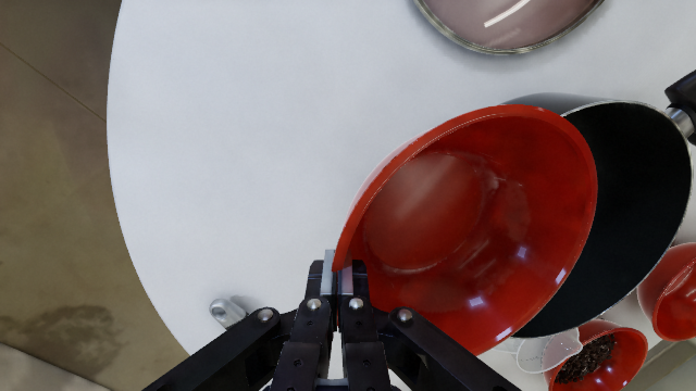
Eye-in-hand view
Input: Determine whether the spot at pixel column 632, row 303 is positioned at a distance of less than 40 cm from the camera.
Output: No.
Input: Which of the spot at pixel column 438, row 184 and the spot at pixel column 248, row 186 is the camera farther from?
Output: It's the spot at pixel column 248, row 186.
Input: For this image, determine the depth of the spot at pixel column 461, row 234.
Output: About 24.4 cm from the camera.
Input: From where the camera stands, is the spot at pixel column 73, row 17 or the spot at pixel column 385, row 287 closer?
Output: Looks like the spot at pixel column 385, row 287.
